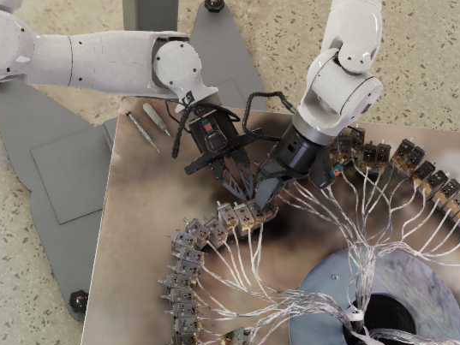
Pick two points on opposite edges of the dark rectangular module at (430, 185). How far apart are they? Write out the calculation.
Real size ≈ 6.4 cm
Edges: (419, 196), (444, 173)
Size in the image = √((444 - 419)² + (196 - 173)²) = 34 px
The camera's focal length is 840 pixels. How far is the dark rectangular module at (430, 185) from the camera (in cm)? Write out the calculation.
Distance = focal length · real size / size in the image = 840 · 6.4 / 34 = 158.1 cm
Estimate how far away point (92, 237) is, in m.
2.407
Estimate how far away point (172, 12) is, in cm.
179.9
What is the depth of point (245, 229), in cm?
146.0
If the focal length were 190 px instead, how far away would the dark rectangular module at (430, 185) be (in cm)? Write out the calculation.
Distance = focal length · real size / size in the image = 190 · 6.4 / 34 = 35.8 cm
